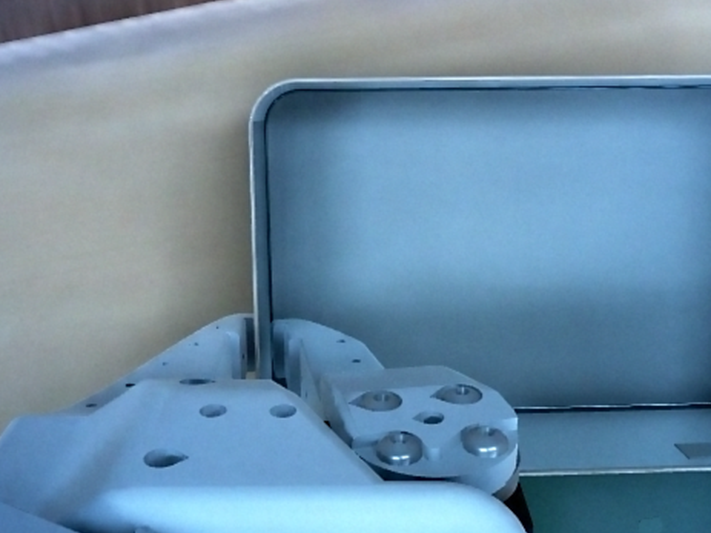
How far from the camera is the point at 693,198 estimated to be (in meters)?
0.205

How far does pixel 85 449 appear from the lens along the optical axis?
10.7 cm

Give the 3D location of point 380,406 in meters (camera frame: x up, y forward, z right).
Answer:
(-0.016, 0.109, 0.003)

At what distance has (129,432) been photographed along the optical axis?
4.05 inches

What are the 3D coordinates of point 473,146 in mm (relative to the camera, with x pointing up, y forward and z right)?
(26, 201, 26)

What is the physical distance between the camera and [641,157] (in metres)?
0.203

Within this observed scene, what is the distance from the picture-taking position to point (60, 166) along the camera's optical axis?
21.7 cm

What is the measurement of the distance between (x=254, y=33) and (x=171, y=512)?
0.147 metres

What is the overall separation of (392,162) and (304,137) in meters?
0.020

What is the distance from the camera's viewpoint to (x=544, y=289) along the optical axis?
8.15 inches

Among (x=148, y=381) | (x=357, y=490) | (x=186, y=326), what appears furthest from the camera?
(x=186, y=326)

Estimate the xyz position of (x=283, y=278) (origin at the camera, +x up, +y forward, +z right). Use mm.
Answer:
(-3, 204, -16)

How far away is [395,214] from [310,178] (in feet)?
0.066

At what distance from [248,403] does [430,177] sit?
0.343ft

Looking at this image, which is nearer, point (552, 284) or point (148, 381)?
point (148, 381)

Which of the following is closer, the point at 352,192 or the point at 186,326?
the point at 352,192

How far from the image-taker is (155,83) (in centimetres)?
21.5

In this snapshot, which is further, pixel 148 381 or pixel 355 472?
pixel 148 381

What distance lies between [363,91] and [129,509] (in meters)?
0.127

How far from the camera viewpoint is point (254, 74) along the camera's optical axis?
0.216 m

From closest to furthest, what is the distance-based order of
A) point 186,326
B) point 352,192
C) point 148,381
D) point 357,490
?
point 357,490
point 148,381
point 352,192
point 186,326

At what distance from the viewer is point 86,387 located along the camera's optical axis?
228mm
